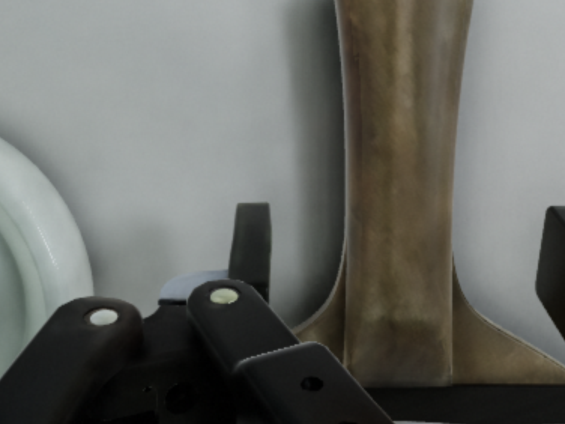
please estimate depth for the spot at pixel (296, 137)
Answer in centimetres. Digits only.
20.0

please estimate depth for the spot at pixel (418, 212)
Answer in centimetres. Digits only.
18.1

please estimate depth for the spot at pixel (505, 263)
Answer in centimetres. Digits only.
20.7

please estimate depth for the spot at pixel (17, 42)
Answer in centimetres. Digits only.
19.5

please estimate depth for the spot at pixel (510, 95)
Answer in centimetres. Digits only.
20.0

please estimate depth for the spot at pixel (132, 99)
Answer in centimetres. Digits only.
19.8

